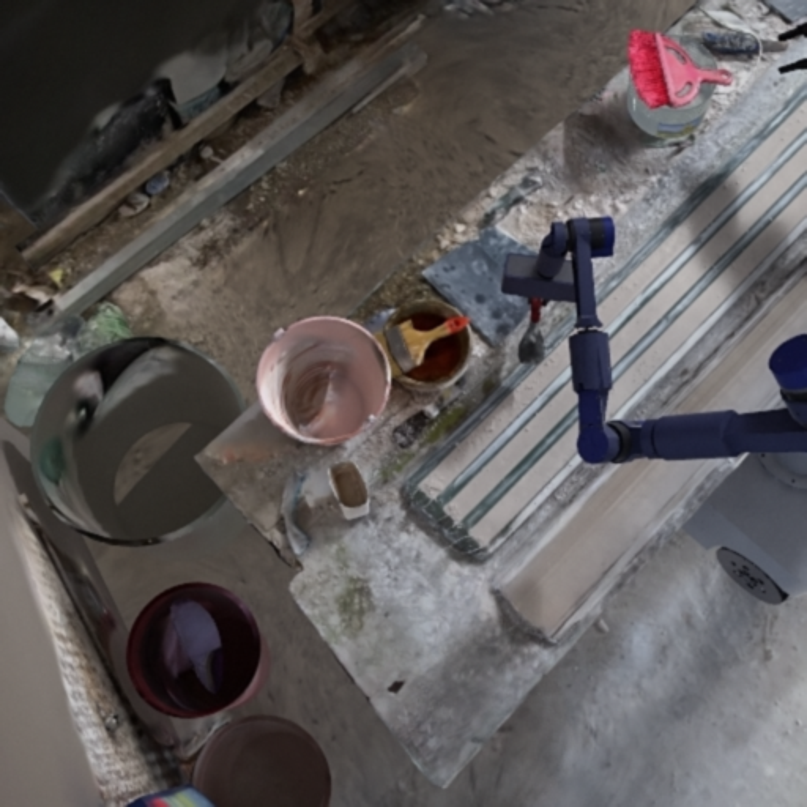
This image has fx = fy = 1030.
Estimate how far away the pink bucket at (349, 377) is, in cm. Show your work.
Actual size ≈ 23.6 cm
Edges: (257, 380), (390, 380)
Size in pixels = 390 - 257 = 133 px
Depth = focal length · actual size / size in pixels = 1030 · 23.6 / 133 = 182.8 cm
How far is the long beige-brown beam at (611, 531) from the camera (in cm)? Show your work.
Actual size ≈ 16.2 cm
Edges: (571, 496), (638, 556)
Size in pixels = √((638 - 571)² + (556 - 496)²) = 90 px
Depth = focal length · actual size / size in pixels = 1030 · 16.2 / 90 = 185.4 cm
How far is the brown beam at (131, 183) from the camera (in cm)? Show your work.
Actual size ≈ 96.1 cm
Edges: (25, 261), (305, 58)
Size in pixels = √((305 - 25)² + (261 - 58)²) = 346 px
Depth = focal length · actual size / size in pixels = 1030 · 96.1 / 346 = 286.1 cm
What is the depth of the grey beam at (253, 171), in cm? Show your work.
Actual size ≈ 134.7 cm
Edges: (33, 329), (422, 51)
Size in pixels = √((422 - 33)² + (329 - 51)²) = 478 px
Depth = focal length · actual size / size in pixels = 1030 · 134.7 / 478 = 290.3 cm
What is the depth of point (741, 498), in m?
2.351
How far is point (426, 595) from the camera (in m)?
1.890
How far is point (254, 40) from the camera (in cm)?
286.2
